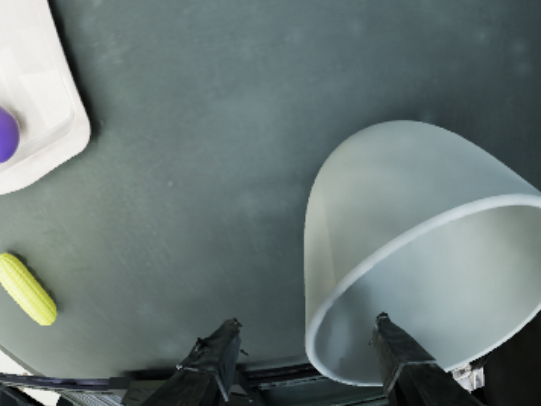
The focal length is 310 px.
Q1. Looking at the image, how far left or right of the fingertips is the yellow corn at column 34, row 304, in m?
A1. Probably 0.244 meters left.

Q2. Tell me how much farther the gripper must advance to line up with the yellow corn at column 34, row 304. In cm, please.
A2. Around 5.6 centimeters forward.

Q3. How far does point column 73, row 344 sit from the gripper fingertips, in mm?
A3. That's about 350 millimeters.

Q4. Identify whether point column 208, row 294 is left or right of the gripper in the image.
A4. Left.

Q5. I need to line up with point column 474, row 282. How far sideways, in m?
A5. From here, 0.104 meters right.

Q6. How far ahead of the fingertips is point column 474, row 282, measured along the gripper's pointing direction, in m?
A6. Roughly 0.039 meters.

